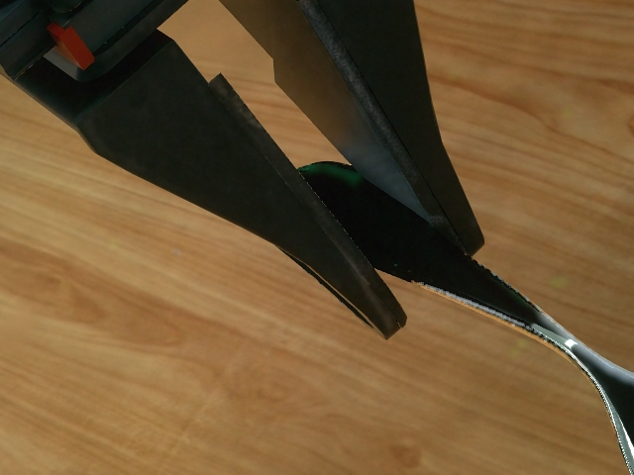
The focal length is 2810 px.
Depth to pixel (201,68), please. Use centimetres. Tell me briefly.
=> 72.5 cm from the camera.
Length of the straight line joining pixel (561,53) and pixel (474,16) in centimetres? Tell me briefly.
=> Around 3.4 cm.
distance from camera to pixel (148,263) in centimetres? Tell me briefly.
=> Around 68.0 cm.
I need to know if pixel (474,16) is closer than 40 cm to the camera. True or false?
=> false
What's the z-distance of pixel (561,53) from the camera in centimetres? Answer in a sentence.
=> It's roughly 66.1 cm from the lens.
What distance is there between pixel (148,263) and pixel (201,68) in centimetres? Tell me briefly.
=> Approximately 6.8 cm.
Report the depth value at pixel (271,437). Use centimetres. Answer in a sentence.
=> The camera is 61.7 cm from pixel (271,437).
